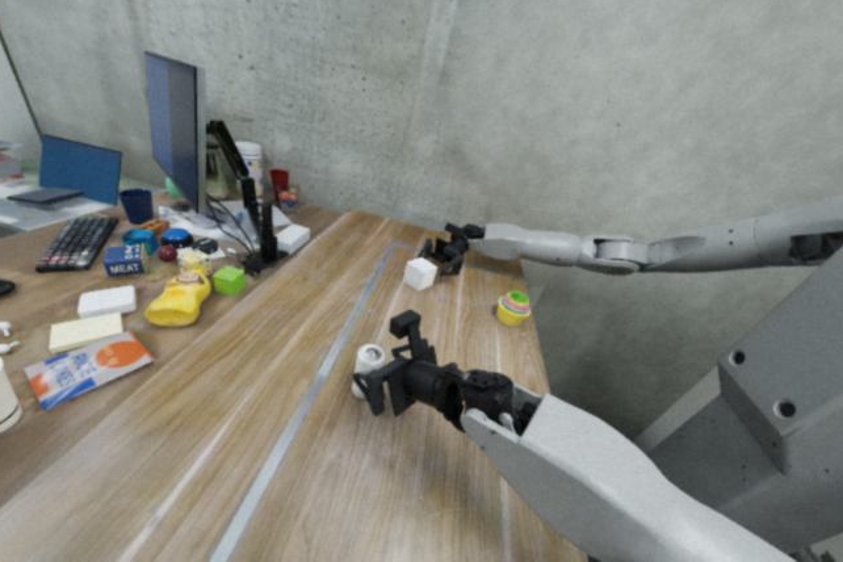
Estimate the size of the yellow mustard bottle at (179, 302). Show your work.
Real size ≈ 17.1 cm
Edges: (161, 325), (204, 273)
Apparent size = sqrt((204 - 161)^2 + (325 - 273)^2) = 67 px
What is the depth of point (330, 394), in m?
0.58
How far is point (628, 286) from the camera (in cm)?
121.9
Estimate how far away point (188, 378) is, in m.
0.56
